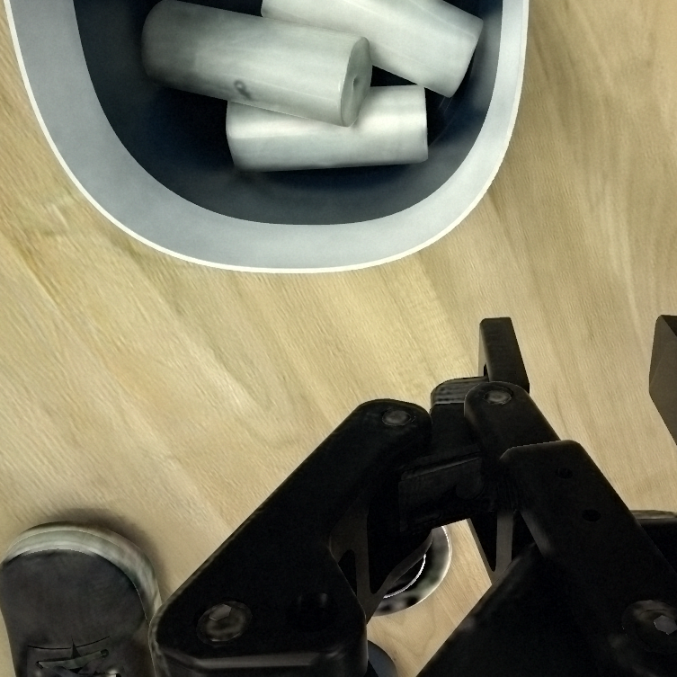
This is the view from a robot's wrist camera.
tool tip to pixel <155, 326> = 9.8 in.
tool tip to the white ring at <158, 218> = 5.2 in.
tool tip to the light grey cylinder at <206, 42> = 7.1 in.
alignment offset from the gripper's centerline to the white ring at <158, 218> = Left: 4.6 in, up: 0.7 in.
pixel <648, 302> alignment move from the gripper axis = Right: 3.1 in, down: 2.5 in.
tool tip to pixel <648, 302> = 8.1 in.
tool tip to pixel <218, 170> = 6.9 in.
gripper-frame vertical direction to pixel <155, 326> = Down.
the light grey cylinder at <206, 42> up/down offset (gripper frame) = Up: 2.5 in.
